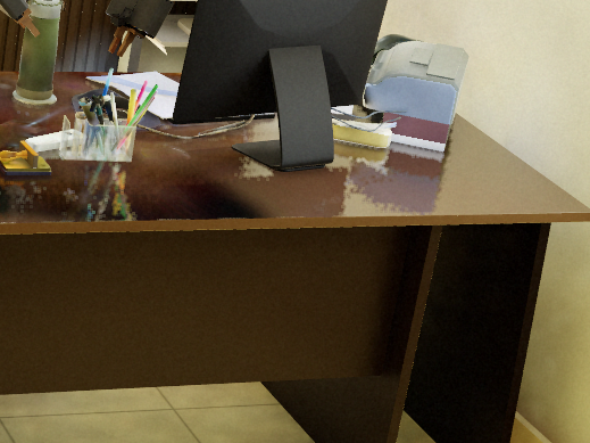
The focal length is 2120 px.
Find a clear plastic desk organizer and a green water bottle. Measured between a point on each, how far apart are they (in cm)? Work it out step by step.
Clear plastic desk organizer: pixel (100, 139), depth ≈ 446.3 cm
Green water bottle: pixel (36, 88), depth ≈ 475.9 cm
Gap in the image plane ≈ 18.6 cm
Depth gap = 475.9 - 446.3 = 29.6 cm
Straight-line distance = √(gap in the image plane² + depth gap²) = √(18.6² + 29.6²) = 35.0 cm
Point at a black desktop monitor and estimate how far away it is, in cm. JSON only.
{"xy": [262, 14], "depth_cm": 448.8}
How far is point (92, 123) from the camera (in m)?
4.44
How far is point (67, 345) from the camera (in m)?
4.42
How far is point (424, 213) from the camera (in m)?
4.44
